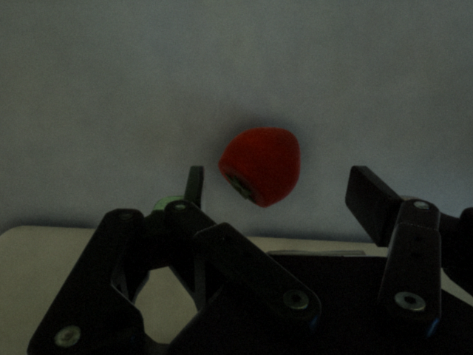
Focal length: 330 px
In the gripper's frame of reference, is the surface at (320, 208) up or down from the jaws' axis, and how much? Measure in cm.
Down: 4.6 cm
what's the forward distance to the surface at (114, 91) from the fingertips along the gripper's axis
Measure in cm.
4.1 cm
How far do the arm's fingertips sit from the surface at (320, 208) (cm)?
7.5 cm
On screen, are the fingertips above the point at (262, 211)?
Yes
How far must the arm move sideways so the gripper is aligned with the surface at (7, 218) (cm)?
Left: 17.5 cm
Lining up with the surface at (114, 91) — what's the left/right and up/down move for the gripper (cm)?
Left: 9.0 cm, up: 3.5 cm
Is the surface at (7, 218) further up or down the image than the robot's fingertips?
Down
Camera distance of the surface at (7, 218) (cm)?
23.0 cm
